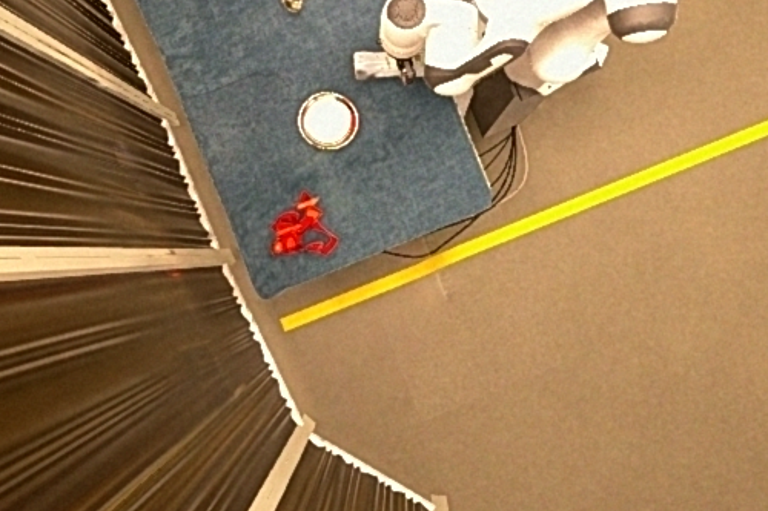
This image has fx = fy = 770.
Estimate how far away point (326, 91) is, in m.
1.796
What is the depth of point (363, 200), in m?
1.794
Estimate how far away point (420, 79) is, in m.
1.807
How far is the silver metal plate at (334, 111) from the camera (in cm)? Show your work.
Real size ≈ 13.8 cm
Edges: (297, 120), (357, 120)
Size in the image = 357 - 297 = 60 px
Distance from the camera = focal length * real size / size in the image = 770 * 13.8 / 60 = 177.1 cm
